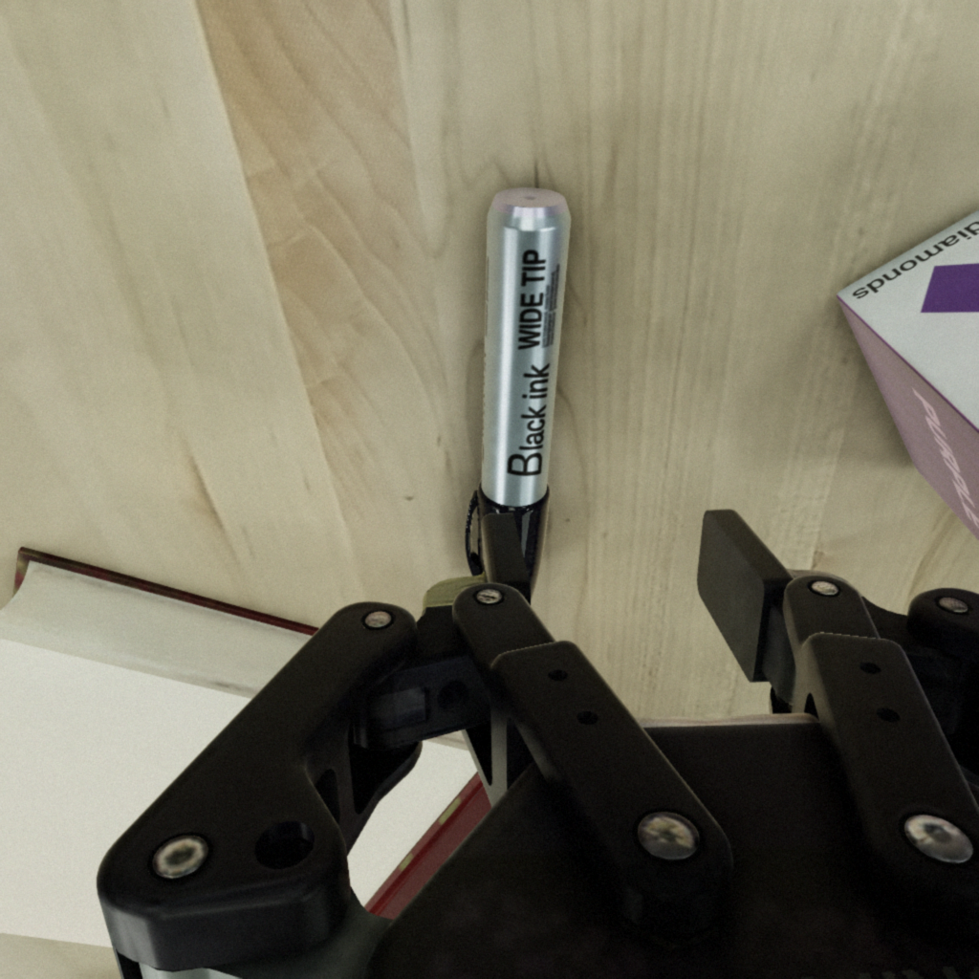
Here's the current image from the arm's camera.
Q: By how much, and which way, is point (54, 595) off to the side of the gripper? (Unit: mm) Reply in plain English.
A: The lateral move that lines the hand up with point (54, 595) is 175mm left.
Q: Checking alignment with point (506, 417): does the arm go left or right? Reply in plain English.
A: In the photo, point (506, 417) is found to the left of the gripper.
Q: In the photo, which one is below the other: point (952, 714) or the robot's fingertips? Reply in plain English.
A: Point (952, 714) appears below the robot's fingertips in the photo.
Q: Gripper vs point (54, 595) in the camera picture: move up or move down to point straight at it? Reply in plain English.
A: Pointing the TCP at point (54, 595) means moving it in the image down.
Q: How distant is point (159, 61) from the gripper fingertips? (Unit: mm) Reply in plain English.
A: Point (159, 61) is located 152mm from the end effector's fingertips.
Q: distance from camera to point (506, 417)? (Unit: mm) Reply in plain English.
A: Point (506, 417) appears at a camera distance of 205mm.
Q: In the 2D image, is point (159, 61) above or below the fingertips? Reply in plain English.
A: In the 2D image, point (159, 61) is above the fingertips.
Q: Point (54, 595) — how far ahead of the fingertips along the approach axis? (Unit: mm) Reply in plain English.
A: Projected onto the approach axis, the distance from the fingertips to point (54, 595) comes to 71mm.
